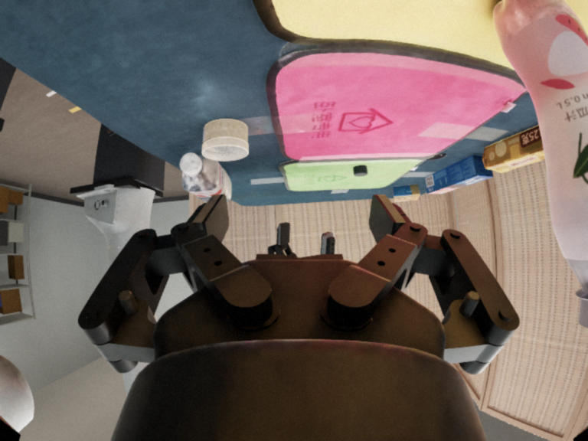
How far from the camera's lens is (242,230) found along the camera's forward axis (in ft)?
4.241

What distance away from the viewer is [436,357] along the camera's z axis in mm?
31

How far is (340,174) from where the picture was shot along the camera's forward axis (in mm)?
569

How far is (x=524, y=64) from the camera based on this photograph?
8.6cm

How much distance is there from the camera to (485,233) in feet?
2.981

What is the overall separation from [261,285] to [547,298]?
3.482 feet

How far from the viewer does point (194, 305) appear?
0.067 meters

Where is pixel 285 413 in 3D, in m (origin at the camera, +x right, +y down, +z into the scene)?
(-0.001, 0.019, 0.021)

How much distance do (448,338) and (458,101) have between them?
0.287 m

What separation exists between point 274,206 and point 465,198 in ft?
3.264

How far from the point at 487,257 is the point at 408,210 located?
51.5cm

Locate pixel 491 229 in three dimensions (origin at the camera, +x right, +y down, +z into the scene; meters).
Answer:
(0.799, 0.036, 0.831)

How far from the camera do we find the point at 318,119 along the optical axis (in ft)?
0.986

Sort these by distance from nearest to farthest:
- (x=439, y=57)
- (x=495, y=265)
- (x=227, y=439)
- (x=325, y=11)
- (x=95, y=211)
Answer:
(x=227, y=439) < (x=325, y=11) < (x=439, y=57) < (x=95, y=211) < (x=495, y=265)

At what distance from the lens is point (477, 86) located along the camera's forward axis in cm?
19.8

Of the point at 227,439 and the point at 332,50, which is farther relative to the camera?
the point at 332,50
